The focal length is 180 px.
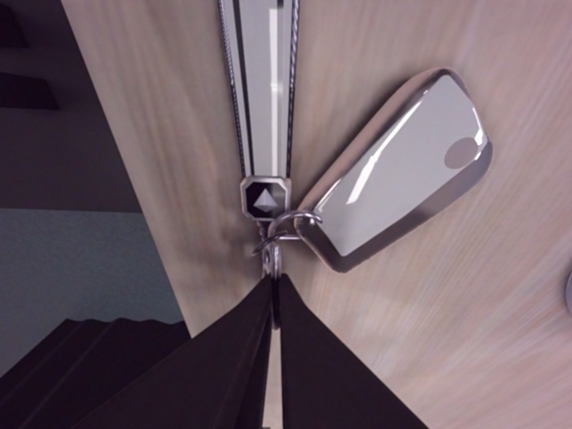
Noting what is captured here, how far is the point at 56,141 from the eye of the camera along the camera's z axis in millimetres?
382

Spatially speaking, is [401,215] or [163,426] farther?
[401,215]

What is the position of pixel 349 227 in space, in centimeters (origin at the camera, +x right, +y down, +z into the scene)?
(2.3, 0.4, 6.3)

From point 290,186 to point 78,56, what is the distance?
52.6 centimetres

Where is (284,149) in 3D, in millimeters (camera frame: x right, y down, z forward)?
(0, -20, 55)

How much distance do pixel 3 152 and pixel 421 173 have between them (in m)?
0.761

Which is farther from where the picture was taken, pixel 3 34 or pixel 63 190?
pixel 63 190

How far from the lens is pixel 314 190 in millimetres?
64

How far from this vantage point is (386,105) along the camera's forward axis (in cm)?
5.2

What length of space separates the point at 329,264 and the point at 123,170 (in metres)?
0.534

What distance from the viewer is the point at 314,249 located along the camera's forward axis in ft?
0.234

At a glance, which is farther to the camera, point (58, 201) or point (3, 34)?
point (58, 201)

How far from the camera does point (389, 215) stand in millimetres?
61

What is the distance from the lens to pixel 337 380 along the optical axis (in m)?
0.027

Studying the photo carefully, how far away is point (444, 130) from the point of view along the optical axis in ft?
0.157

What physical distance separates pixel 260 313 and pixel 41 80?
1.937ft

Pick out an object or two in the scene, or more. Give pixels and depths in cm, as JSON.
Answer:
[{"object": "key fob keychain", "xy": [386, 182], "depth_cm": 5.5}]

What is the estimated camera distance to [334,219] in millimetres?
61
